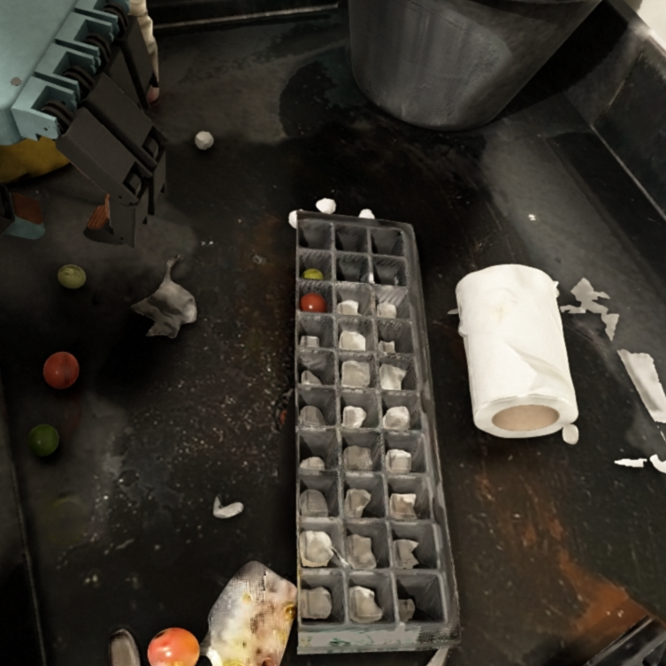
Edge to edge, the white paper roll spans 62 millimeters.
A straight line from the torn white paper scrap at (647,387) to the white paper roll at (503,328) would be 141 millimeters long.
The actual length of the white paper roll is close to 118 millimeters.
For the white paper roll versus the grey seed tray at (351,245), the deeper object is the grey seed tray.
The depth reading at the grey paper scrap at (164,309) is 468 millimeters.
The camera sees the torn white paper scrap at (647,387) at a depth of 485 millimeters.
